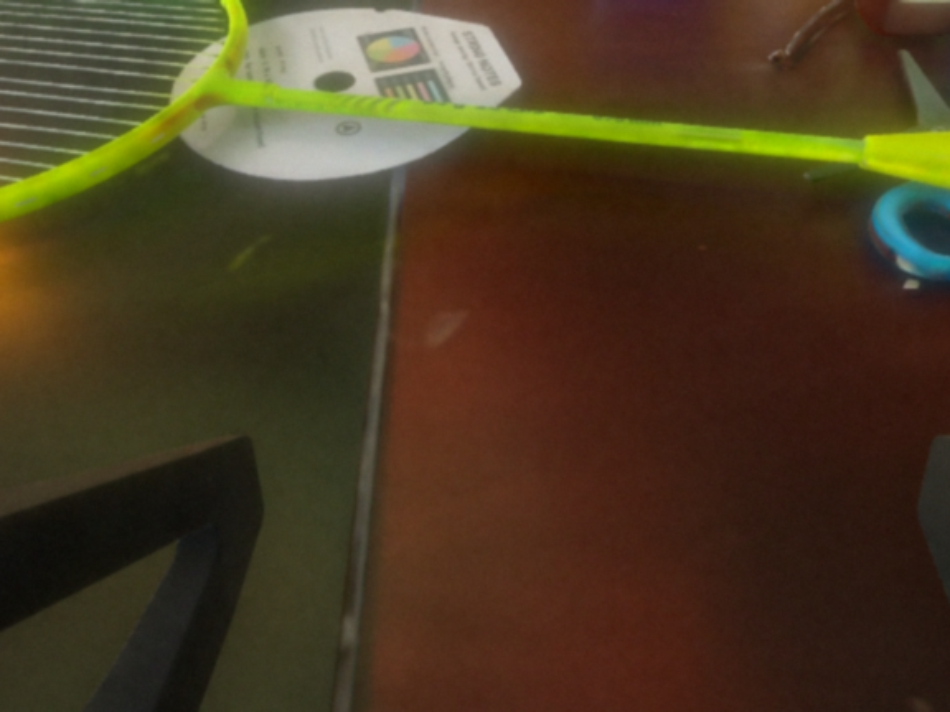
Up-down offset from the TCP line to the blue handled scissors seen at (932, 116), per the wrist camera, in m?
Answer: 0.029 up
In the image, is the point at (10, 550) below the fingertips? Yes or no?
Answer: Yes
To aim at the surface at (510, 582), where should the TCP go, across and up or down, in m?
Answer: 0.015 to the left and 0.045 down
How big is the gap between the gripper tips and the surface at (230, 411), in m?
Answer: 0.113
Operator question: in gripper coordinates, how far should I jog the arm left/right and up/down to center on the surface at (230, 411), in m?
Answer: 0.085 to the left and 0.026 down
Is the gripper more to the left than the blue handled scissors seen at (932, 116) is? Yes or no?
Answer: Yes
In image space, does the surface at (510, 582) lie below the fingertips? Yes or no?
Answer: Yes
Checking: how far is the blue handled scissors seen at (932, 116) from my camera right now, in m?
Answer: 0.274
